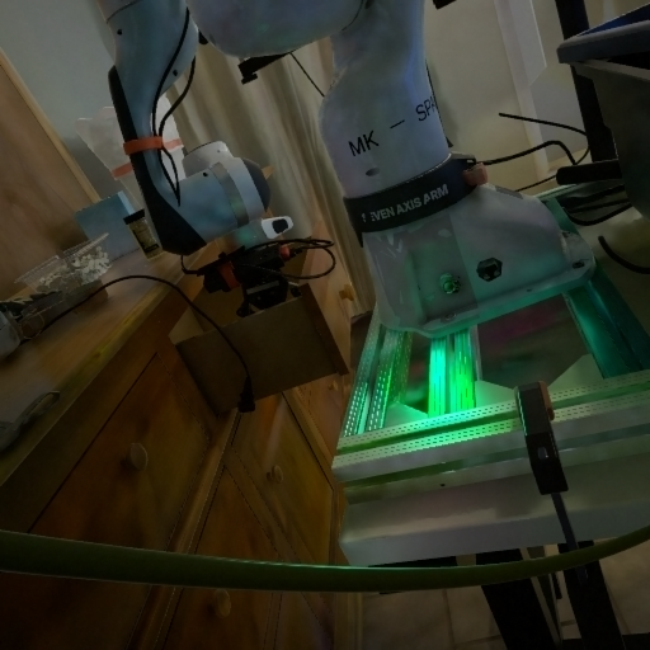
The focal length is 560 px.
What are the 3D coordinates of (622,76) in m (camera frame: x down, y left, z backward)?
(-0.180, -0.215, -0.402)

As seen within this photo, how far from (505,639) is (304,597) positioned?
402 mm

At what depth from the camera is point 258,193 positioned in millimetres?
790

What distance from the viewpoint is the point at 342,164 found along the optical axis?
520 mm

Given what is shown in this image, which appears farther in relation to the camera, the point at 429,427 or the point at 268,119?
the point at 268,119

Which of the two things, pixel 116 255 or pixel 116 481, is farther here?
pixel 116 255

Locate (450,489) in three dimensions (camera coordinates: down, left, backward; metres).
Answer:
(0.118, -0.090, -0.398)

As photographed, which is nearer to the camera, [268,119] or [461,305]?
[461,305]

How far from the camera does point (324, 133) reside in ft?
1.700

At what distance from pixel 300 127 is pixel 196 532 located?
1.965 metres

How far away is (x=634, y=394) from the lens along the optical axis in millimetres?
352

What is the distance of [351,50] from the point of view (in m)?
0.519

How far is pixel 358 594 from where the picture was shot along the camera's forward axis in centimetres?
124.6

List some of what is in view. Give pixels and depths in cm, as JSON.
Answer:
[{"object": "gray pot holder", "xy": [10, 431], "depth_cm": 45.7}, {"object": "power cord", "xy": [249, 404], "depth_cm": 88.5}]

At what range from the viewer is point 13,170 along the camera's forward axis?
1229 millimetres

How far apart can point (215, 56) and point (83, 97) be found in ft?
2.223

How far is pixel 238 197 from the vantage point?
2.560 ft

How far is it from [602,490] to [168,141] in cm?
152.4
